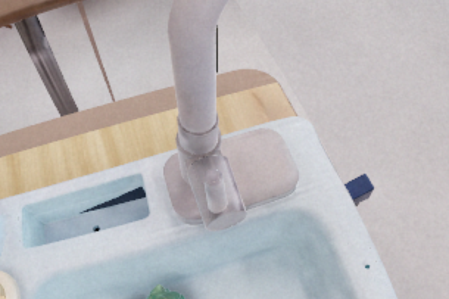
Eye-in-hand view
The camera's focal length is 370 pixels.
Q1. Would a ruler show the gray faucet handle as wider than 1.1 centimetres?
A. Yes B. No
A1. A

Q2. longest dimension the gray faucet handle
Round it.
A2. 4 centimetres

